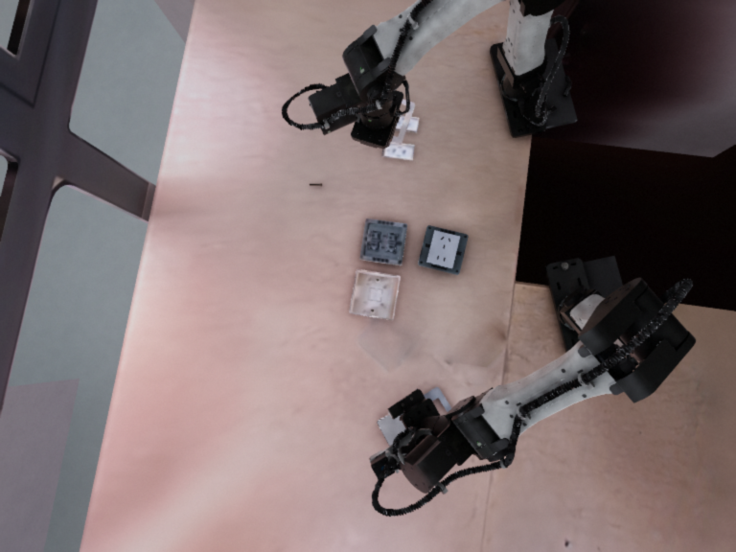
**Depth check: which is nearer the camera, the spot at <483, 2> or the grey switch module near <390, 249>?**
The spot at <483, 2>.

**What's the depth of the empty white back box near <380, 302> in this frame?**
Approximately 1.011 m.

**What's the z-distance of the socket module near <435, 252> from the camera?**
Approximately 0.990 m.

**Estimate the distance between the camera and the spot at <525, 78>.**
Approximately 0.916 m.

